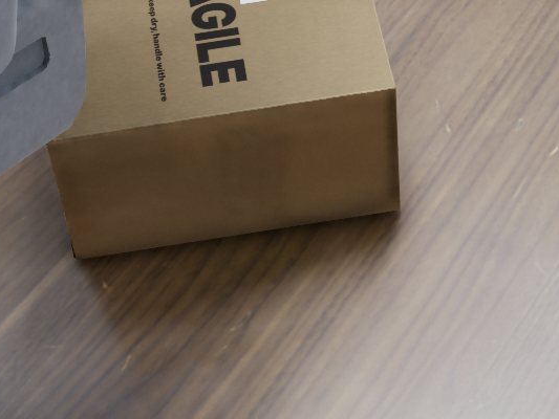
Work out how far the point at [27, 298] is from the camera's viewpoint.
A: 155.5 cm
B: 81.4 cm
B
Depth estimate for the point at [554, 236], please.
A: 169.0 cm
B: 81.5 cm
B
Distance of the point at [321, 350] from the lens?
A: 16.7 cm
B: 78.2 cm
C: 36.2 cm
B
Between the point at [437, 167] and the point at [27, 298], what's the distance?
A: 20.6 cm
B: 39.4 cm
A
